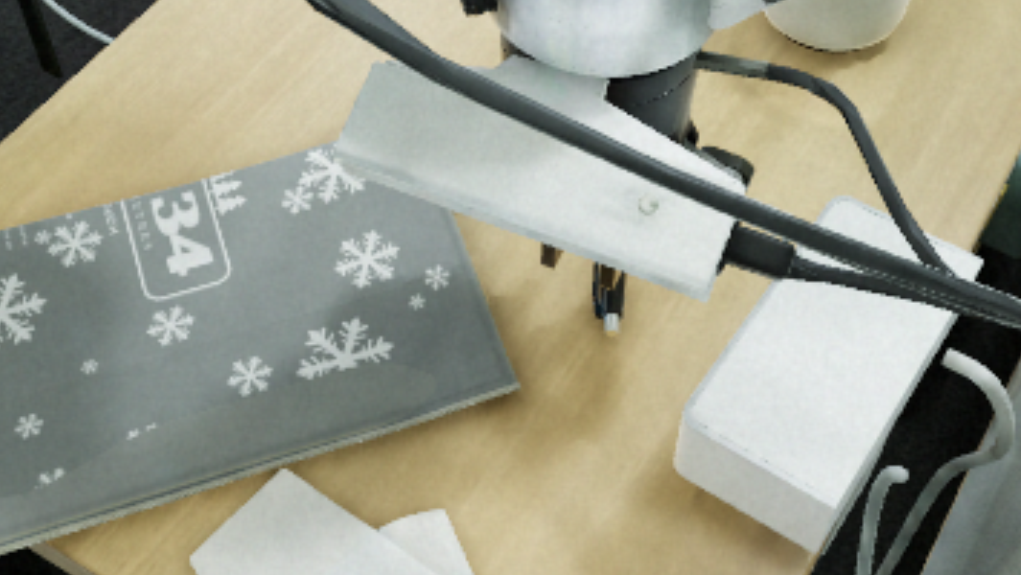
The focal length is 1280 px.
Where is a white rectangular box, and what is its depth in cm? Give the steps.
Location: (809, 349)
Endpoints: (727, 347), (888, 435)
Apparent size = √((888 − 727)² + (435 − 347)²) = 183 px
True size ≈ 7.4 cm
Distance = focal length × true size / apparent size = 1280 × 7.4 / 183 = 51.8 cm
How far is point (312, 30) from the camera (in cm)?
74.2
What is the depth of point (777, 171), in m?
0.677
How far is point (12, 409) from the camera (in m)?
0.590
